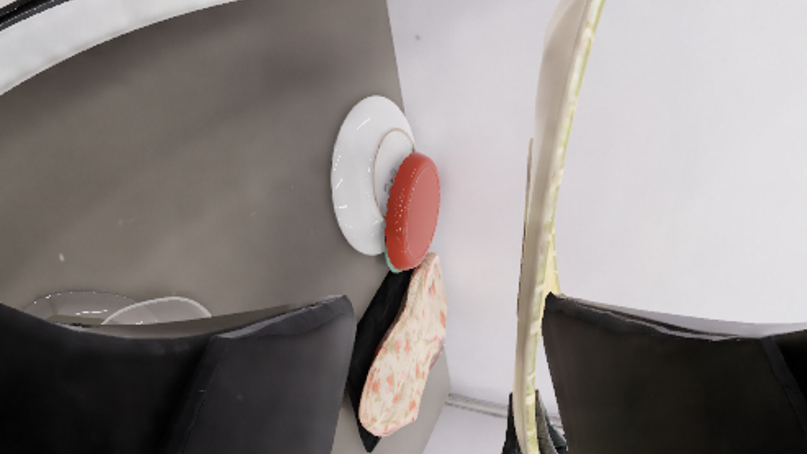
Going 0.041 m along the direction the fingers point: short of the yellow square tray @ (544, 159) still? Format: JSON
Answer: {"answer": false}
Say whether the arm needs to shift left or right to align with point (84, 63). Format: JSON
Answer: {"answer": "left"}
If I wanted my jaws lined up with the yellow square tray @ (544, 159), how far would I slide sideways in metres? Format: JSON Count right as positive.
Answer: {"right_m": 0.028}
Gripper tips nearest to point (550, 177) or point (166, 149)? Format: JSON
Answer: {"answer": "point (550, 177)"}
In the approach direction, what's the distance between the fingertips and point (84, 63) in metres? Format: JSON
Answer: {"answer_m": 0.108}
